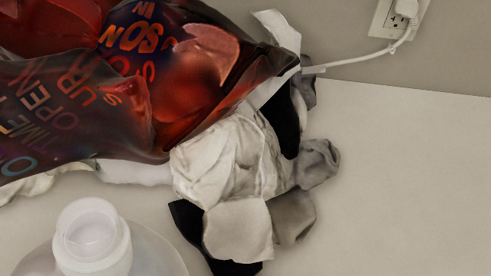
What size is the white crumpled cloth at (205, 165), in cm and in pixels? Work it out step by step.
Real size ≈ 11.5 cm
Edges: (171, 174), (262, 151)
Size in pixels = √((262 − 171)² + (174 − 151)²) = 94 px
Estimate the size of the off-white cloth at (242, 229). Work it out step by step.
Real size ≈ 8.7 cm
Edges: (201, 235), (272, 226)
Size in pixels = √((272 − 201)² + (235 − 226)²) = 72 px
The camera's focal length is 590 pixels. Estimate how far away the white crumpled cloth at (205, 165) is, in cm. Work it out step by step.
Distance from the camera = focal length × real size / size in pixels = 590 × 11.5 / 94 = 72.2 cm
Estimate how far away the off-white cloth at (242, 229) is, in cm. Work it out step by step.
Distance from the camera = focal length × real size / size in pixels = 590 × 8.7 / 72 = 71.3 cm
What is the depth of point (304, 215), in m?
0.78
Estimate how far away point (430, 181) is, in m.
0.86
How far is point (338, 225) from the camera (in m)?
0.80
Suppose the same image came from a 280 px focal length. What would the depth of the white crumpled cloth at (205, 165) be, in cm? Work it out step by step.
Distance from the camera = focal length × real size / size in pixels = 280 × 11.5 / 94 = 34.3 cm
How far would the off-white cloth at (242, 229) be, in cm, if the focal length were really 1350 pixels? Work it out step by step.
Distance from the camera = focal length × real size / size in pixels = 1350 × 8.7 / 72 = 163.1 cm
